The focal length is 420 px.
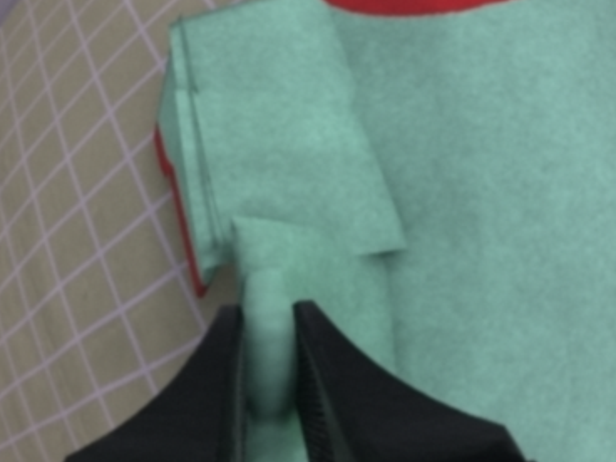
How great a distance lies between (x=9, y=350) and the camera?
26.7cm

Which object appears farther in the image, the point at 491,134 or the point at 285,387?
the point at 491,134

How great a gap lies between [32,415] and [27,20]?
355 millimetres

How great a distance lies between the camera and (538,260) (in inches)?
6.04

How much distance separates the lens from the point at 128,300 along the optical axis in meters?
0.225

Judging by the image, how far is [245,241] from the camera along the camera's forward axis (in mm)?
123

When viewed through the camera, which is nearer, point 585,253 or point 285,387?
point 285,387

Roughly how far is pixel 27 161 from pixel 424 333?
0.988ft

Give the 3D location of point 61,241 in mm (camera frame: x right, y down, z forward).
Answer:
(-165, 6, 251)

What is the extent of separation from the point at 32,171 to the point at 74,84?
7.4 centimetres

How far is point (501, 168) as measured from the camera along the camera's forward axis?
16.1cm

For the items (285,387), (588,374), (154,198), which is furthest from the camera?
(154,198)

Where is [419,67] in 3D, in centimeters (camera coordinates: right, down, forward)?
(5.1, -7.2, 17.6)

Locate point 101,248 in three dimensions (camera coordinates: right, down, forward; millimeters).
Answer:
(-126, 10, 236)

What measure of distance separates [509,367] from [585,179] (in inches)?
3.19

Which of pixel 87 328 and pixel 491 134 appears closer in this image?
pixel 491 134

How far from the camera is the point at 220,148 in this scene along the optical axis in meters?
0.156

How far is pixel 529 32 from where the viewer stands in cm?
16.0

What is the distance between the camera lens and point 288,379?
0.093 metres

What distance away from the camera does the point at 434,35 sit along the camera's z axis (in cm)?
17.4

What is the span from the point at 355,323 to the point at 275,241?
0.049m

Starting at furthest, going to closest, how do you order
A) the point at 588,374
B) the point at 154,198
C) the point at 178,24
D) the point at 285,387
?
1. the point at 154,198
2. the point at 178,24
3. the point at 588,374
4. the point at 285,387

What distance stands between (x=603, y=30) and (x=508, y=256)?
0.116 meters
